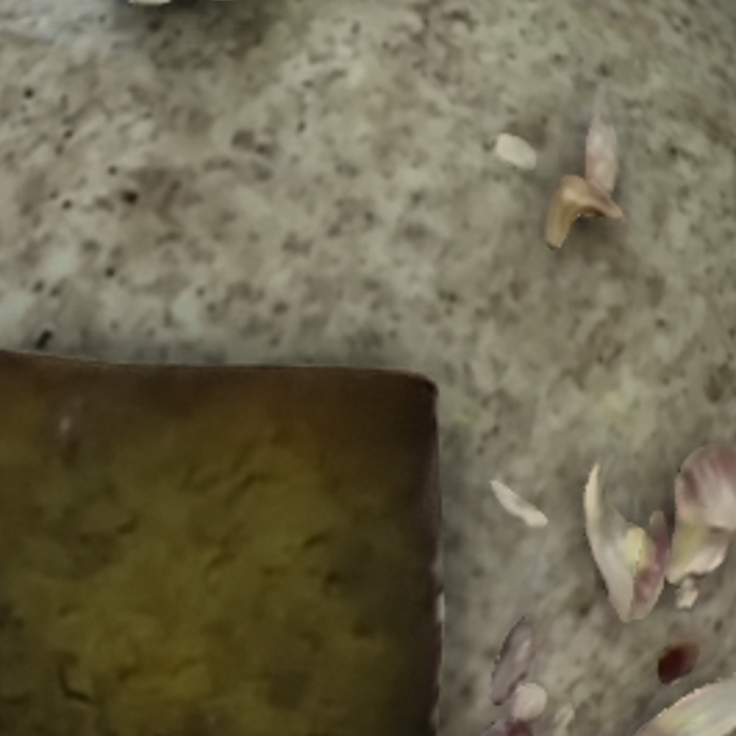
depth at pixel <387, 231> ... 12 centimetres
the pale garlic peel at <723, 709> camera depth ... 12 centimetres
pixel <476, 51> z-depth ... 13 centimetres
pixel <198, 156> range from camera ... 11 centimetres
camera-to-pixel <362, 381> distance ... 10 centimetres
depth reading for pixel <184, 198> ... 11 centimetres
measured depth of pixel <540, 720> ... 12 centimetres
